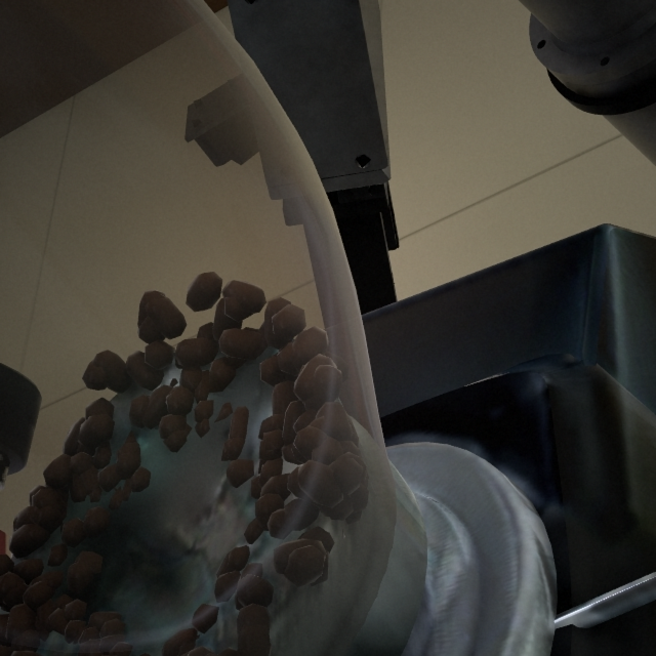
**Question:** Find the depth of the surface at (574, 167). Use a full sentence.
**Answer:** The distance from the camera to the surface at (574, 167) is 2442 millimeters.

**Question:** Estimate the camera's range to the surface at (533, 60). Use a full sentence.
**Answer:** The surface at (533, 60) has a depth from the camera of 2592 millimeters.

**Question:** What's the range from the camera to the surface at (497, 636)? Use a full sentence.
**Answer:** Seen from the camera, the surface at (497, 636) lies at a depth of 484 millimeters.

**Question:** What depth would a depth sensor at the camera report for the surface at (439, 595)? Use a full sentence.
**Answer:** As far as I can tell, the surface at (439, 595) is 496 millimeters from the camera.

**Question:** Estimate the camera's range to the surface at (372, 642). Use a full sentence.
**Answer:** The camera sees the surface at (372, 642) at a depth of 465 millimeters.

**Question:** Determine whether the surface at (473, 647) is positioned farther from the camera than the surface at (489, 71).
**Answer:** No

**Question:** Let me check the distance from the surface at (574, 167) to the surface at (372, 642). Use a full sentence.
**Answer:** Taking depth into account, the surface at (574, 167) and the surface at (372, 642) are 2009 millimeters apart.

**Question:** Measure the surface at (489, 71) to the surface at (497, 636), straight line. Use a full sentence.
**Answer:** A string stretched from the surface at (489, 71) to the surface at (497, 636) would measure 2192 millimeters.

